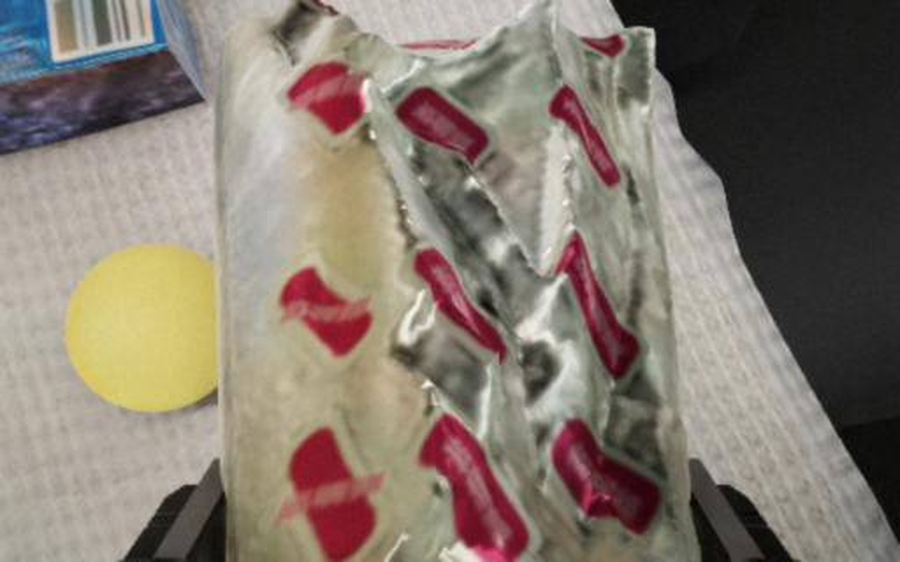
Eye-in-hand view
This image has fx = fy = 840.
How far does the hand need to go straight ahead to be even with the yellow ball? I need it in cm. Around 12.3 cm forward.
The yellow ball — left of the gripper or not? Yes
